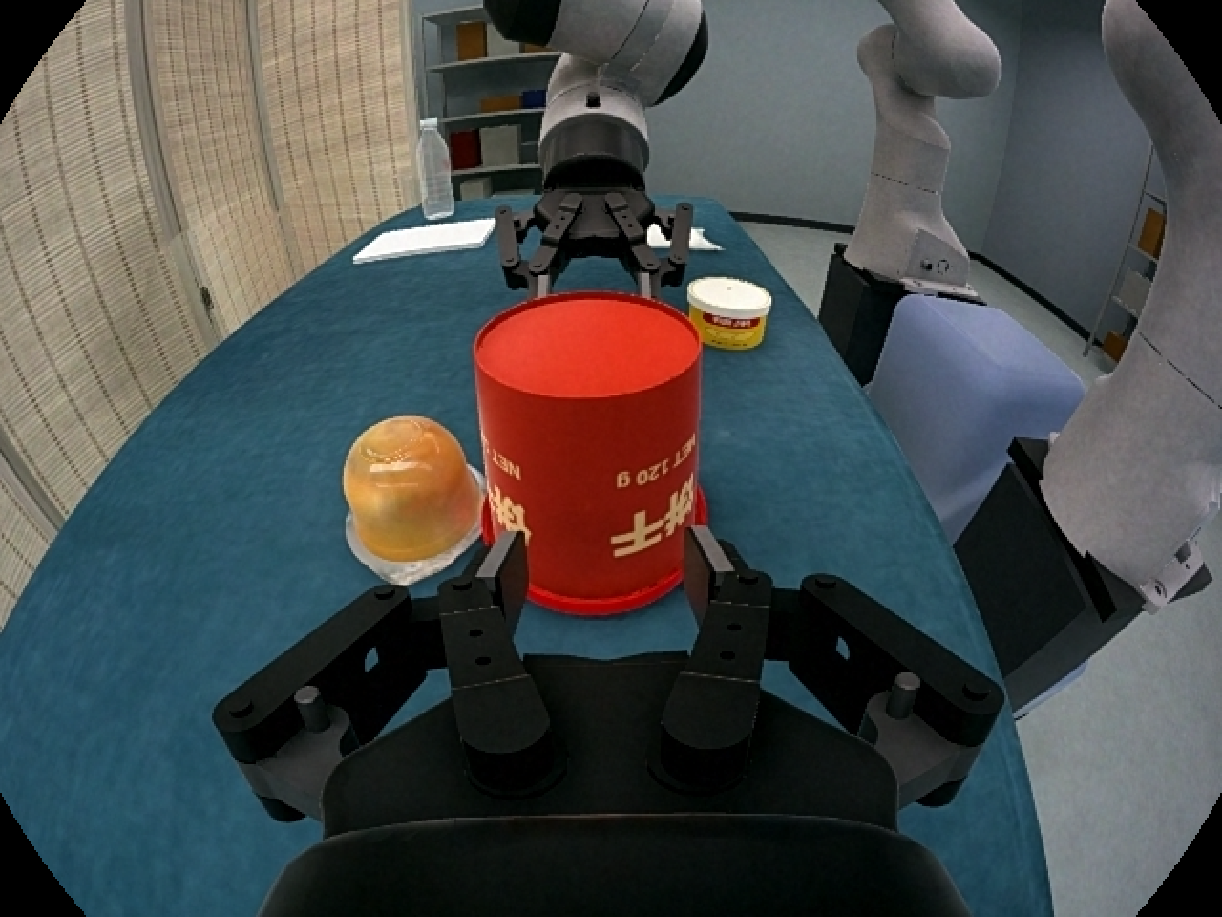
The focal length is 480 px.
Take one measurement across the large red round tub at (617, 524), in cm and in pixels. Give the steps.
Physical size ≈ 14.3 cm
Edge pixels: (587, 292), (587, 601)
Size in the image = 601 − 292 = 309 px
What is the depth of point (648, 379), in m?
0.167
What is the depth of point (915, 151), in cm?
44.3
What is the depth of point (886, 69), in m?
0.416
